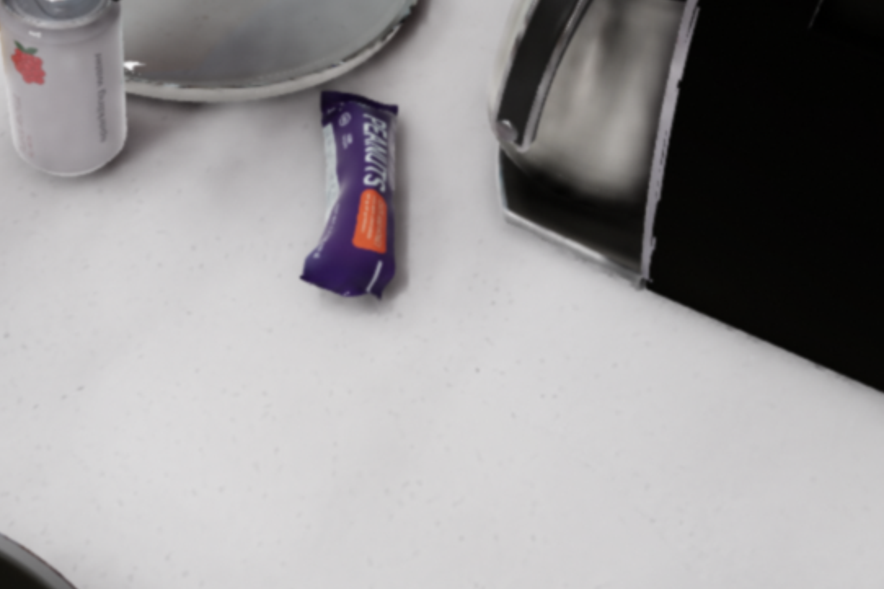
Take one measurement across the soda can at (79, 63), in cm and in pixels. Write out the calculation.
Actual span ≈ 5.6 cm
Opposite edges: (5, 71), (123, 59)
Span in pixels = √((123 − 5)² + (71 − 59)²) = 119 px
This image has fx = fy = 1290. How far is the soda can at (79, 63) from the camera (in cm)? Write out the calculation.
Distance = focal length × actual span / span in pixels = 1290 × 5.6 / 119 = 60.7 cm
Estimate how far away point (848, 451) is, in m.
0.62
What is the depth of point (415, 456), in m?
0.58
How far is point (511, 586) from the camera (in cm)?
54.3
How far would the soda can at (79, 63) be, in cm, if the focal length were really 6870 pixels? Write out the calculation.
Distance = focal length × actual span / span in pixels = 6870 × 5.6 / 119 = 323.3 cm
